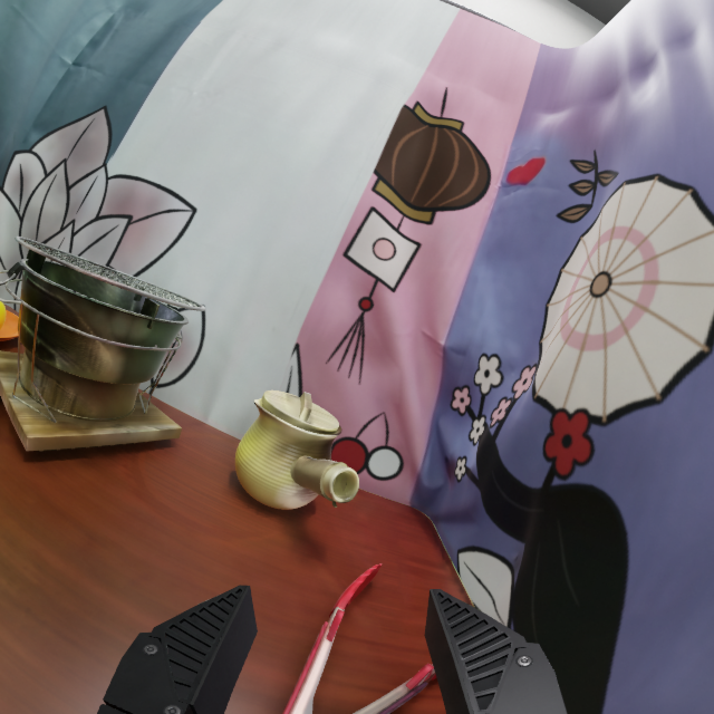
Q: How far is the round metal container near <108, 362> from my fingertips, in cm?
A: 30.4 cm.
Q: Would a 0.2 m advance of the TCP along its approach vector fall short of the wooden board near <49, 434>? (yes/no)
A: No.
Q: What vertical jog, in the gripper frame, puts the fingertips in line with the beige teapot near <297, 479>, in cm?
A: Down 1.6 cm.
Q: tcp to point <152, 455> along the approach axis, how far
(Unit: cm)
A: 23.3 cm.
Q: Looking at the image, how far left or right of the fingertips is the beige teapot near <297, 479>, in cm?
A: Left 5.5 cm.
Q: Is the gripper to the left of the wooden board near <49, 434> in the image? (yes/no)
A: No.
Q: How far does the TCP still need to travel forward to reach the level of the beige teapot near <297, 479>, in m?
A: 0.226 m.
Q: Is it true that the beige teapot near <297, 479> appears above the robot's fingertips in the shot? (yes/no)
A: Yes.
